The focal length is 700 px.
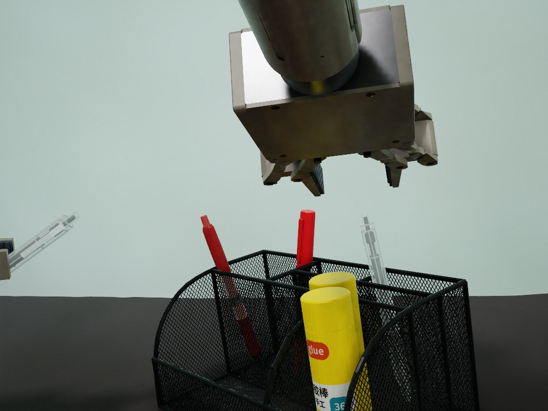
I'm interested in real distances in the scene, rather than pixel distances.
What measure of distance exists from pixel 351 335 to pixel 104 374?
13.25 inches

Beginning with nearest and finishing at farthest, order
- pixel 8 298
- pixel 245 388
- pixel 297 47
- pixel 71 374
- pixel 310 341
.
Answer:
pixel 297 47, pixel 310 341, pixel 245 388, pixel 71 374, pixel 8 298

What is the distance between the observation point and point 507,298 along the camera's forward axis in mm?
715

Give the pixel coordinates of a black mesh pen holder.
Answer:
(279, 358)

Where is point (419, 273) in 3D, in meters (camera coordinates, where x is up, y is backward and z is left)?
(-0.049, -0.499, -0.104)

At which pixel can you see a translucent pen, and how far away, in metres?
[31,247], 0.469 metres

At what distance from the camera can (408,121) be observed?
0.34 m

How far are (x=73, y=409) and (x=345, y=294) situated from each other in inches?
12.16

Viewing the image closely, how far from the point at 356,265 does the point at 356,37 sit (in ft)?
0.95

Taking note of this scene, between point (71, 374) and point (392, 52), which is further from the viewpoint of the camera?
point (71, 374)

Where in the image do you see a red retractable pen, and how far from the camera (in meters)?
(207,230), 0.593 meters

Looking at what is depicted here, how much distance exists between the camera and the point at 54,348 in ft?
2.51

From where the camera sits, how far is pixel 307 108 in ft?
1.05

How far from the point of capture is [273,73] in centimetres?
31.6

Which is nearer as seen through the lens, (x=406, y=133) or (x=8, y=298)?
(x=406, y=133)

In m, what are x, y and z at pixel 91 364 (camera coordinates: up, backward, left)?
(-0.160, -0.702, 0.184)

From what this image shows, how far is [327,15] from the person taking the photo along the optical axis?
0.24m

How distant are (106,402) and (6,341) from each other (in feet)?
0.88

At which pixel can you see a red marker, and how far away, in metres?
(306,231), 0.573 metres

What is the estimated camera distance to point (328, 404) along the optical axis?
42.1 centimetres

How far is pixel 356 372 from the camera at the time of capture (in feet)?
1.34
